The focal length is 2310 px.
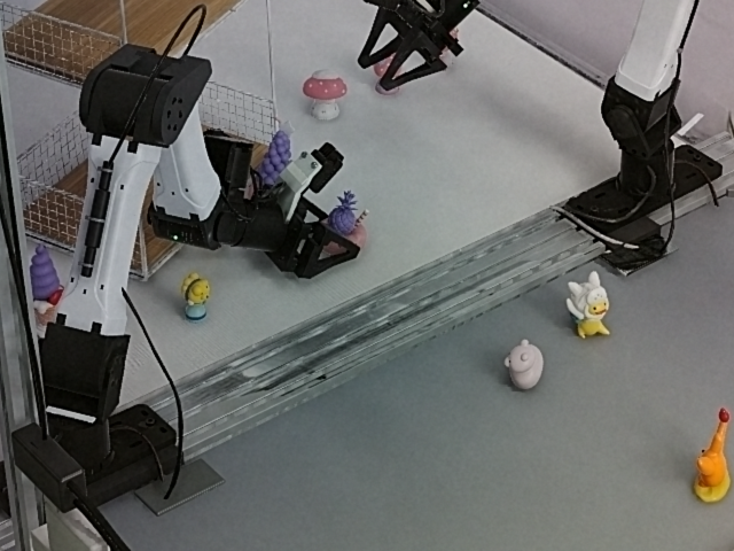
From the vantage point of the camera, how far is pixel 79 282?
230.9cm

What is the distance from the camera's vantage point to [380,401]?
8.194 feet

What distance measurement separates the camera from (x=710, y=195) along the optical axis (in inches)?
109.64

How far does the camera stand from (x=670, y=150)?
2729 millimetres

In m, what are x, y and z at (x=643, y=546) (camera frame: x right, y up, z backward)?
(0.277, -0.272, -2.313)

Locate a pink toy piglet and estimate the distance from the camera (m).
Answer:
(520, 365), 2.487 m

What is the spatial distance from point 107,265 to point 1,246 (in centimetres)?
52.2

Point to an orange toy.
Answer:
(708, 481)

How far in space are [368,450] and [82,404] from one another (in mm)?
310

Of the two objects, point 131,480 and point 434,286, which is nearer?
point 131,480

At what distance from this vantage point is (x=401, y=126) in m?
2.93

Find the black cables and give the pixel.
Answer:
(16,235)

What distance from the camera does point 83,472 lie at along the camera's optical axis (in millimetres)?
1827

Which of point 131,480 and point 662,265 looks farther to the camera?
point 662,265

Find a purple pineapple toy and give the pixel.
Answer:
(352, 231)

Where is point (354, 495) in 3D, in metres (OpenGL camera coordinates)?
(-0.012, -0.226, -2.377)

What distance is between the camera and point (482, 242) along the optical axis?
107.84 inches

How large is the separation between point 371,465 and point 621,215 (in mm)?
508

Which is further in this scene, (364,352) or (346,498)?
(364,352)

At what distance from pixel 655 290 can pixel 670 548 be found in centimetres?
42.6

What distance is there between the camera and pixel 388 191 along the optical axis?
9.234 ft
